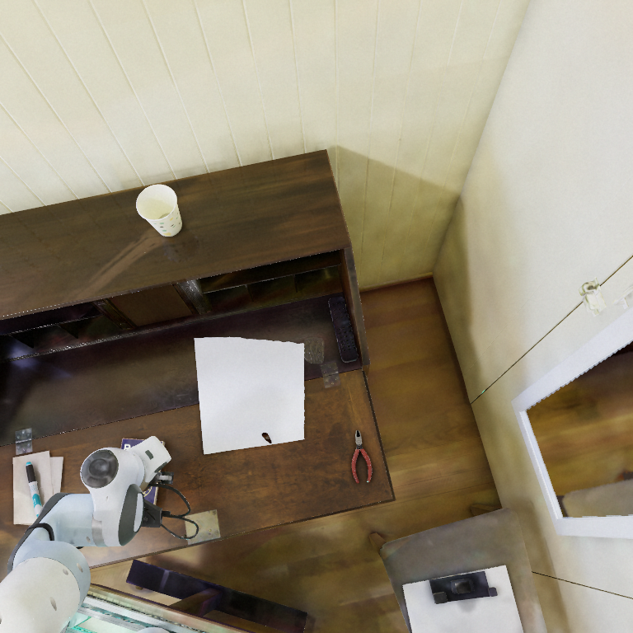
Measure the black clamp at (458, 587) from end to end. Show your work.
Actual span ≈ 15.7 cm
Endpoints: (432, 591), (487, 583)
Span in pixels = √((487 − 432)² + (591 − 583)²) = 56 px
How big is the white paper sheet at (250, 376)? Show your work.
Actual span ≈ 28.3 cm
Endpoints: (248, 338), (256, 446)
Span in pixels = √((256 − 248)² + (446 − 338)²) = 108 px
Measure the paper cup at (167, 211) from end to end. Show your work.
Actual span ≈ 12.1 cm
Endpoints: (143, 190), (182, 225)
Span in pixels = √((182 − 143)² + (225 − 190)²) = 52 px
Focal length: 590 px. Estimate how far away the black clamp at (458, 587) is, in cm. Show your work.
Distance = focal length × actual span / span in pixels = 590 × 15.7 / 56 = 165.4 cm
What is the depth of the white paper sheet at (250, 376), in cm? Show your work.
Distance = focal length × actual span / span in pixels = 590 × 28.3 / 108 = 154.6 cm
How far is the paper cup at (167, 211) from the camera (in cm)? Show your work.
Distance = focal length × actual span / span in pixels = 590 × 12.1 / 52 = 137.3 cm
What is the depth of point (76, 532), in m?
1.064
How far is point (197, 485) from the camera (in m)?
1.451
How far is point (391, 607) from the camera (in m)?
2.060
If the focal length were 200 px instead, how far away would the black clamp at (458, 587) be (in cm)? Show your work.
Distance = focal length × actual span / span in pixels = 200 × 15.7 / 56 = 56.1 cm
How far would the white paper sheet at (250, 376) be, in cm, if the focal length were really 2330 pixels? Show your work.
Distance = focal length × actual span / span in pixels = 2330 × 28.3 / 108 = 610.5 cm
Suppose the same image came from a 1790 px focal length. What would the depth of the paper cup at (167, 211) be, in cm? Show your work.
Distance = focal length × actual span / span in pixels = 1790 × 12.1 / 52 = 416.5 cm
